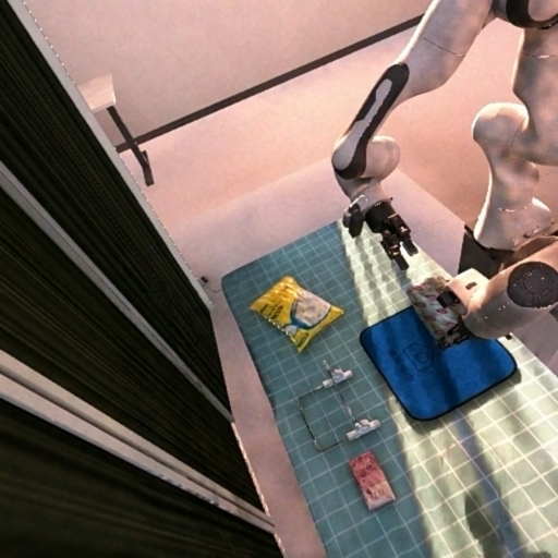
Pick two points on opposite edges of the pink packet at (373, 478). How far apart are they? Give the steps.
Physical span ≈ 6.0 cm
Opposite edges: (358, 487), (383, 474)
Apparent span = √((383 − 358)² + (487 − 474)²) = 28 px
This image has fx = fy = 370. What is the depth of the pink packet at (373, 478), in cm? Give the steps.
Depth = focal length × physical span / apparent span = 370 × 6.0 / 28 = 79.3 cm
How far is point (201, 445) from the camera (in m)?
1.07
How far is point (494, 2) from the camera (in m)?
0.68
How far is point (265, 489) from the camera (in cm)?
147.5
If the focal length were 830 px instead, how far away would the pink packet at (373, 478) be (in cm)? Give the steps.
Depth = focal length × physical span / apparent span = 830 × 6.0 / 28 = 177.9 cm
